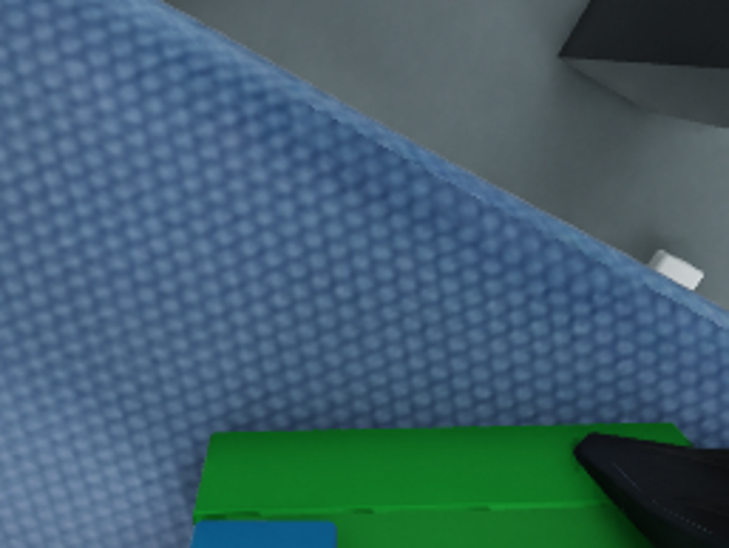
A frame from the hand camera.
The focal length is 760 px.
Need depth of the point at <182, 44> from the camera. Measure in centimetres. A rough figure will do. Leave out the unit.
18
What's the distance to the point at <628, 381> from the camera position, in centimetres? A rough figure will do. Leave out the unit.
21
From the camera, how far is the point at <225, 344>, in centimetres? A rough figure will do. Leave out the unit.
20
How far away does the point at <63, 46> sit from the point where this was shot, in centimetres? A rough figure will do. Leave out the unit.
18
